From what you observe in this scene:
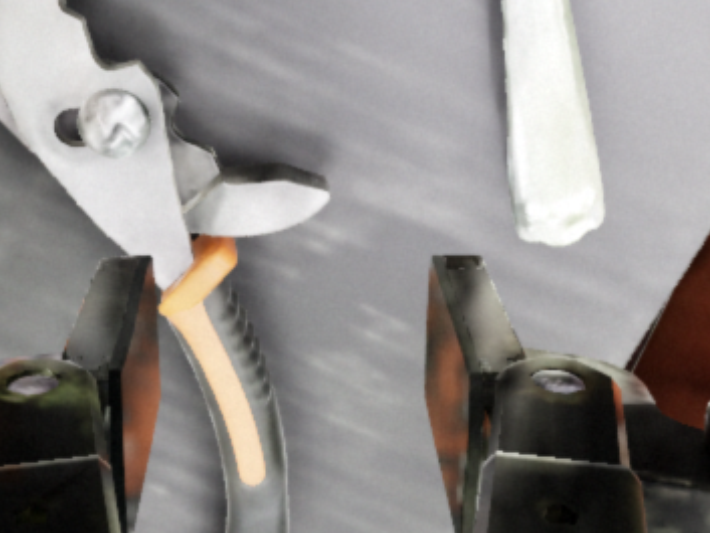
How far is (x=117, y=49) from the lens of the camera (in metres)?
0.210

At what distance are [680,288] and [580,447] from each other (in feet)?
3.264

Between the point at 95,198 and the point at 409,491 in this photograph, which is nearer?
the point at 95,198

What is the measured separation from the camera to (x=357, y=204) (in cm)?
22.6

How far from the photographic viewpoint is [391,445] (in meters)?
0.247

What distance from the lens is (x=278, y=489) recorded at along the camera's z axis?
0.754ft

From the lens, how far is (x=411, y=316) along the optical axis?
0.236 metres

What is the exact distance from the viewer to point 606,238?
23.4cm

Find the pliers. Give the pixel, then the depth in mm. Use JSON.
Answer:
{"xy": [29, 71], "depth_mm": 197}

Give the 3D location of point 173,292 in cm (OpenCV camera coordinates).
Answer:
(-3.3, 0.5, 21.1)

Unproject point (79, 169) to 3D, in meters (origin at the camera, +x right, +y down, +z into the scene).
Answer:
(-0.049, -0.017, 0.205)

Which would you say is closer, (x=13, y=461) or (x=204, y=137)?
(x=13, y=461)

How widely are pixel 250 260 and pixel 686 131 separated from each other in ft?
0.289

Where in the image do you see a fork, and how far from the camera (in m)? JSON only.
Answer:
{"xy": [554, 210], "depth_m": 0.228}

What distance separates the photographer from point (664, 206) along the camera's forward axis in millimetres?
232

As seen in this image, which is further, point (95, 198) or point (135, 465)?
point (95, 198)

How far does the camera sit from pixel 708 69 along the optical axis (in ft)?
0.731

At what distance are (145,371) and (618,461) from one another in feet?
0.208

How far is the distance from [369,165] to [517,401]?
121 mm
